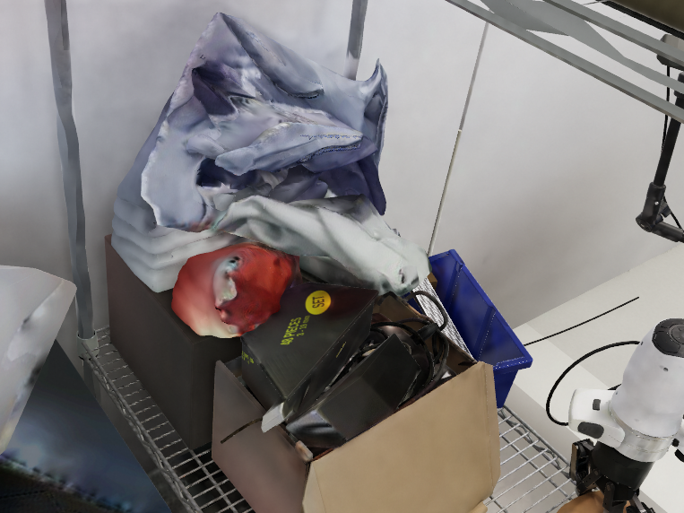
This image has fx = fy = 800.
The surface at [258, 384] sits 101.0 cm from the camera.
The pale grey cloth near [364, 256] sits 112.0 cm from the camera.
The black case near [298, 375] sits 96.9 cm from the camera.
